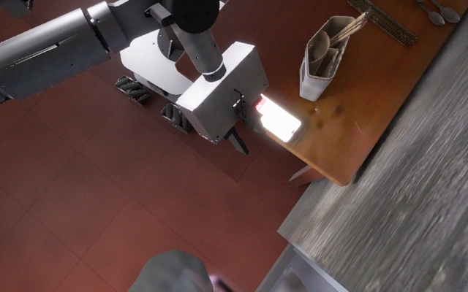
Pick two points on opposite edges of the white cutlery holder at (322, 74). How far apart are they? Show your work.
Actual size ≈ 8.8 cm
Edge pixels: (305, 48), (339, 62)
Apparent size = sqrt((339 - 305)^2 + (62 - 48)^2) = 37 px
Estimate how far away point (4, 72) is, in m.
0.26
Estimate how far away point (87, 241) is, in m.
1.50
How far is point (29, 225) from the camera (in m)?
1.53
